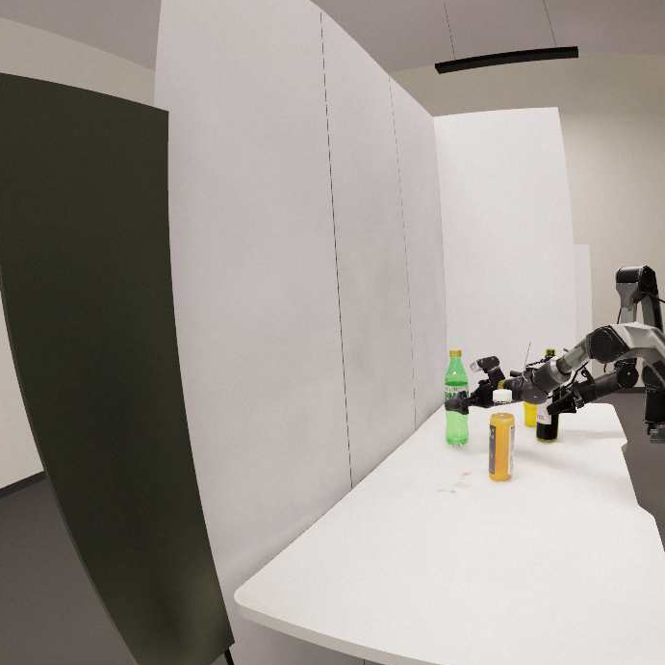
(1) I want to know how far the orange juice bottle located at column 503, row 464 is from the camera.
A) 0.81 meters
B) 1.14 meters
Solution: A
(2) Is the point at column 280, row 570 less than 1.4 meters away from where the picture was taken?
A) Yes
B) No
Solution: A
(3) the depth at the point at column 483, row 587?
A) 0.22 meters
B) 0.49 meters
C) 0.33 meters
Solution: B
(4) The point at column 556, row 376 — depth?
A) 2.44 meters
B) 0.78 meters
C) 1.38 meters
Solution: B
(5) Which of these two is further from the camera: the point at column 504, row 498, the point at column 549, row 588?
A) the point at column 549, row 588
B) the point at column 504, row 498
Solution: B
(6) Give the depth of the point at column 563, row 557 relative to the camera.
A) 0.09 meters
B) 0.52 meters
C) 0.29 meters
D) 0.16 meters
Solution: B
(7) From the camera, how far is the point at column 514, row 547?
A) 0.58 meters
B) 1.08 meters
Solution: A
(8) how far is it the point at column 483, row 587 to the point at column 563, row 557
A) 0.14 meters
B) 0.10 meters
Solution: A
